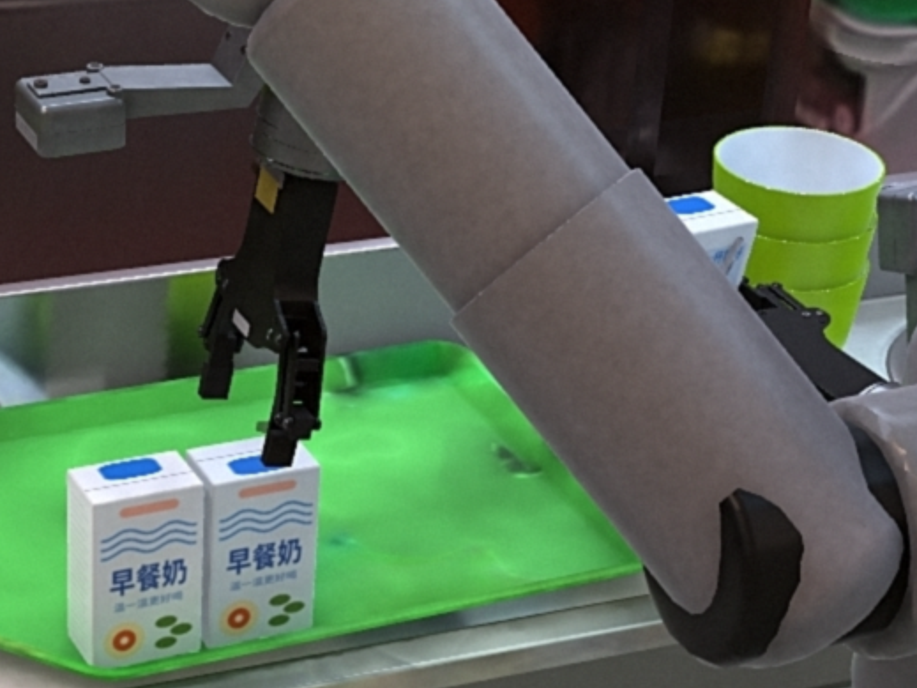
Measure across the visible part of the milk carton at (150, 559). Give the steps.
Actual size ≈ 7.2 cm
Endpoints: (67, 559), (202, 559)
Size in pixels = 202 − 67 = 135 px
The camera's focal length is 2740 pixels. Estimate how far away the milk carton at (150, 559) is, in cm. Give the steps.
Distance from the camera = focal length × actual size ÷ size in pixels = 2740 × 7.2 ÷ 135 = 146.1 cm
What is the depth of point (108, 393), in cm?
168.6
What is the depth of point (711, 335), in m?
0.974
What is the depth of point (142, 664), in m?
1.435
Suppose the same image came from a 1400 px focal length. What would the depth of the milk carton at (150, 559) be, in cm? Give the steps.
Distance from the camera = focal length × actual size ÷ size in pixels = 1400 × 7.2 ÷ 135 = 74.7 cm
